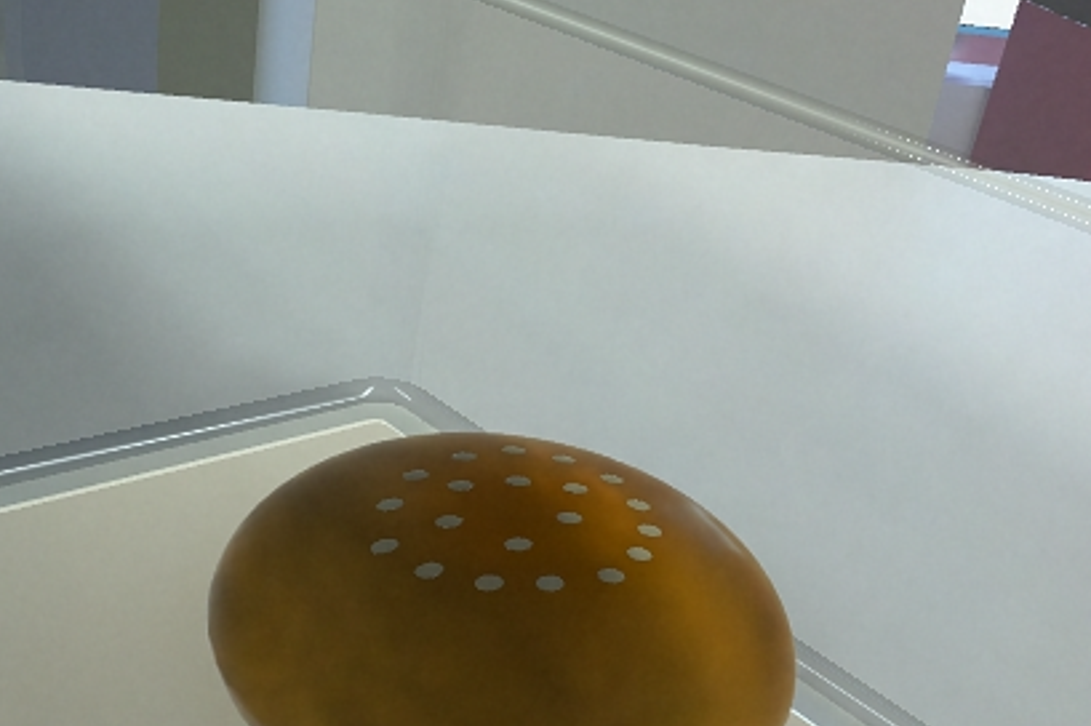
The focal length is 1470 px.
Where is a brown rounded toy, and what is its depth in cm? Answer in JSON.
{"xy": [529, 655], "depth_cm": 15.4}
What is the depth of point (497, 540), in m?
0.167
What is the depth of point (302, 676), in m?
0.155
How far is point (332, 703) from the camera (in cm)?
15.3
